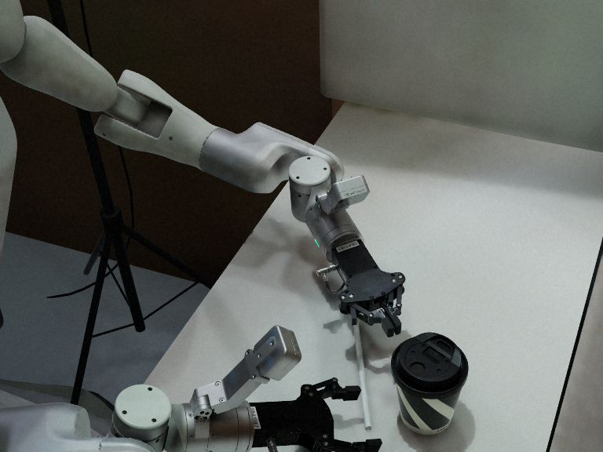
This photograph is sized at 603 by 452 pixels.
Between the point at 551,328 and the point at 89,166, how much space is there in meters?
1.267

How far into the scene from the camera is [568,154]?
1415 millimetres

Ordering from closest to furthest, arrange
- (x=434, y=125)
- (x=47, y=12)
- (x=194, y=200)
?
(x=434, y=125) → (x=47, y=12) → (x=194, y=200)

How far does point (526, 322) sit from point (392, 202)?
31.0cm

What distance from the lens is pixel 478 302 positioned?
1.174 meters

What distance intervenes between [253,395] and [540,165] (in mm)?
643

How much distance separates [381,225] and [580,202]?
31.7 cm

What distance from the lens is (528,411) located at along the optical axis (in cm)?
103.4

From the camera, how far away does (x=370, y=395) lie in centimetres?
106.3

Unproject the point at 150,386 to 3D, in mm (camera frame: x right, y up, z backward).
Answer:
(-159, -169, -886)

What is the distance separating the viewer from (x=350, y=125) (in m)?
1.510

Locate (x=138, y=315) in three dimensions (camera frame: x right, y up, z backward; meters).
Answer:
(-0.369, -0.203, -1.903)

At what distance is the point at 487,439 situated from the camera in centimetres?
100.8

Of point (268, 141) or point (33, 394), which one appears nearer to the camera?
point (268, 141)

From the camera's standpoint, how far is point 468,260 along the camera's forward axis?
1.238m

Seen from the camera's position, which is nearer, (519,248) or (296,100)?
(519,248)

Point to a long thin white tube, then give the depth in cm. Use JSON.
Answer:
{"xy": [358, 348], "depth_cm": 111.2}

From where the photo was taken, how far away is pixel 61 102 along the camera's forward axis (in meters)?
1.924
